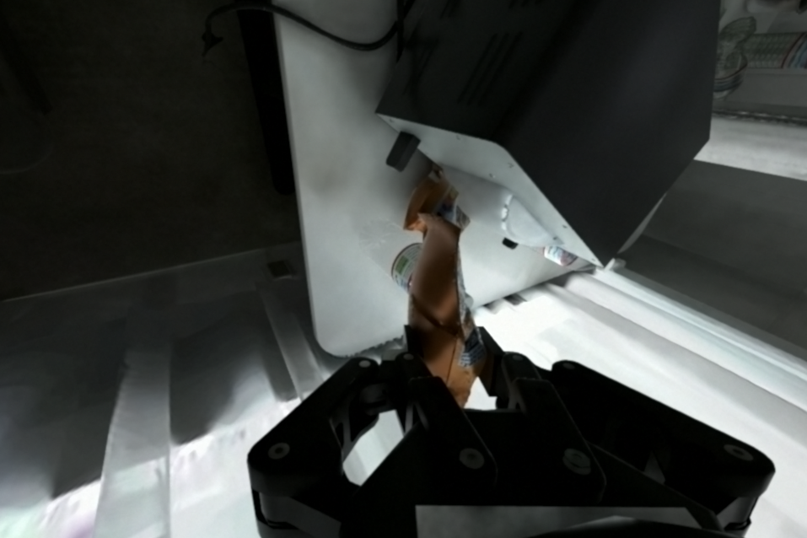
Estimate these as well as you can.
Q: in the gripper's frame, how should the end effector translate to align with the black oven at (568, 128)? Use meters.
Lining up the fingers on the black oven at (568, 128) means moving them 0.110 metres to the right and 0.133 metres up.

Q: in the gripper's frame, how should the end effector translate to align with the power cord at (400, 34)? Use meters.
Lining up the fingers on the power cord means moving them 0.018 metres to the left and 0.245 metres up.

The power cord: still ahead of the fingertips after they advance 0.08 metres in the direction they face?
Yes

